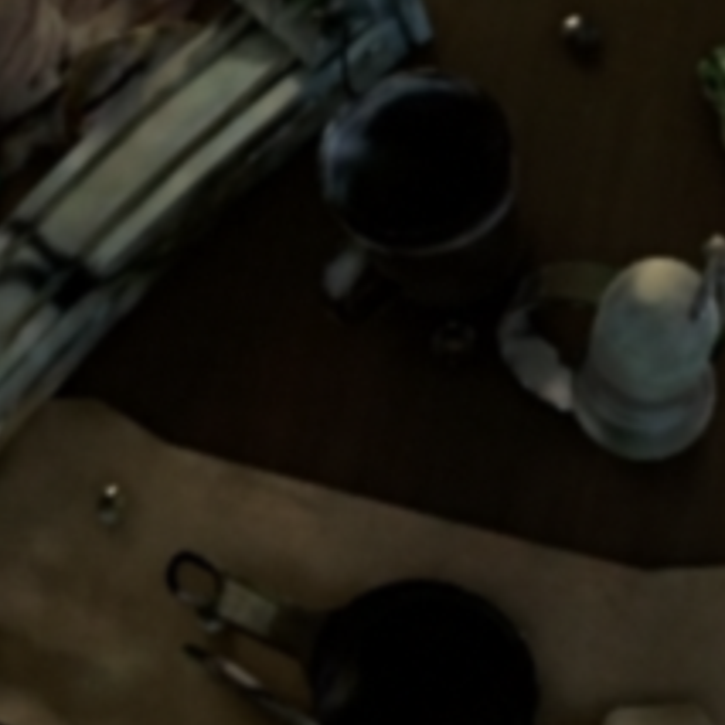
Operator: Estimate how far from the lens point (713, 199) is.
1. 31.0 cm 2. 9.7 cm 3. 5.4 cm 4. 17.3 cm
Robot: 1
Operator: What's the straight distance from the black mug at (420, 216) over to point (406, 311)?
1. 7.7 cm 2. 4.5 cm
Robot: 2
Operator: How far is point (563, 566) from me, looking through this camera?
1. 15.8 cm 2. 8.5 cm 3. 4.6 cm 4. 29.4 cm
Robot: 4
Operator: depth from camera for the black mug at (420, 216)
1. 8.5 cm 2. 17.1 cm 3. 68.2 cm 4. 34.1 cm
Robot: 4
